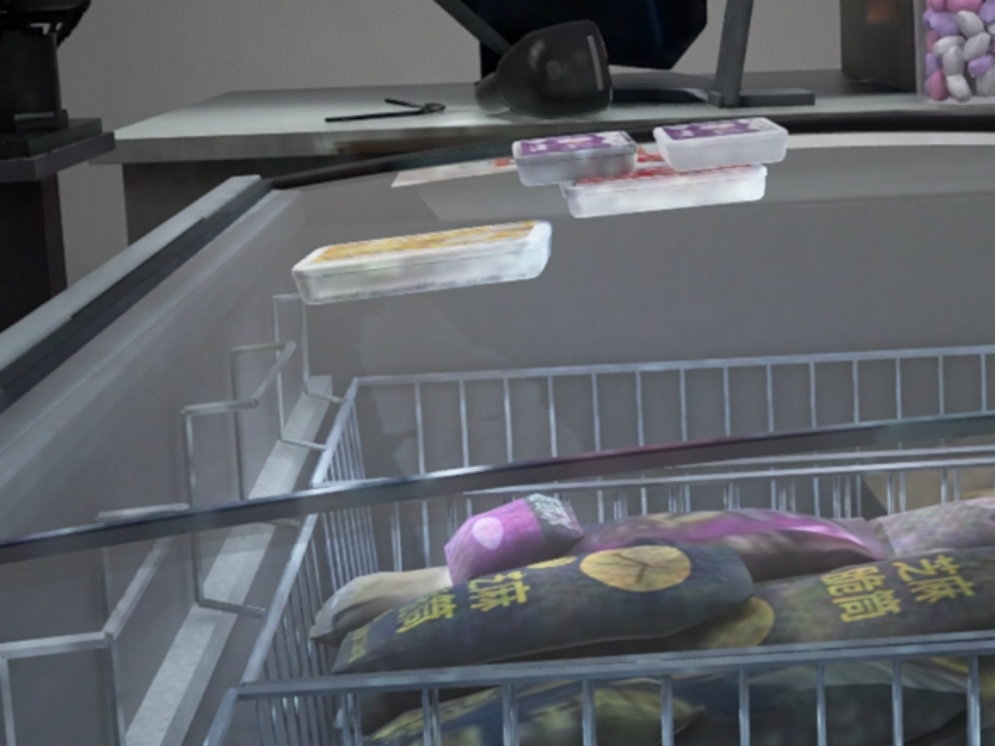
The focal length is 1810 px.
<question>Before I pick it up, is the black handheld barcode scanner wider than 0.1 m?</question>
<answer>no</answer>
